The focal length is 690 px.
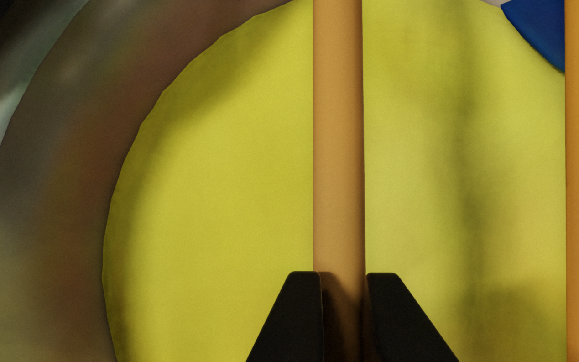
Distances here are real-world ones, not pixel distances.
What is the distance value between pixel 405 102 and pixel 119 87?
59 mm

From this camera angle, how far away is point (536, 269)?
0.152 meters

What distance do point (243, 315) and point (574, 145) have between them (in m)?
0.076

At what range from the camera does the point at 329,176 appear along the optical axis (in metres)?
0.095

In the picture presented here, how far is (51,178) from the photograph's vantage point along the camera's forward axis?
129 mm

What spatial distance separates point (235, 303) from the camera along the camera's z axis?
0.147m

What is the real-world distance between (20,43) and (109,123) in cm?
2.9

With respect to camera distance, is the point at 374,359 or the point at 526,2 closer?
the point at 374,359

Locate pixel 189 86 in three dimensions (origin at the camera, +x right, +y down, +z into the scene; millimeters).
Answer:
(-21, -20, 146)

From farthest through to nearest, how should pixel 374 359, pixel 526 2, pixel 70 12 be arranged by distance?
pixel 526 2, pixel 70 12, pixel 374 359

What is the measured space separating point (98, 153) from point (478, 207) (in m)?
0.081

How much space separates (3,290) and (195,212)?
0.137 ft

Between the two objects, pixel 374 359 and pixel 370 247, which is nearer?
pixel 374 359

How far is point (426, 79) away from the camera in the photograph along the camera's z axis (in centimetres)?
15.0

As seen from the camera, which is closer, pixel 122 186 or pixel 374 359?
pixel 374 359

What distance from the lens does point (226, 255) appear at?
0.148m

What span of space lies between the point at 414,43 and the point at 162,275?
0.244ft

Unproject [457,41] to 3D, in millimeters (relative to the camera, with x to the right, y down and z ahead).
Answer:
(37, -30, 150)

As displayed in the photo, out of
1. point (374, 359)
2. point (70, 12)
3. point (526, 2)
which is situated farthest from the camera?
point (526, 2)

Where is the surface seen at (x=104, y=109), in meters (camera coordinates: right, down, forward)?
(-0.036, -0.014, 0.135)

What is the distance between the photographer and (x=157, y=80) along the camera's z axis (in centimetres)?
14.3

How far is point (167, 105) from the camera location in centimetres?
14.6

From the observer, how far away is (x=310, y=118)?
148 mm
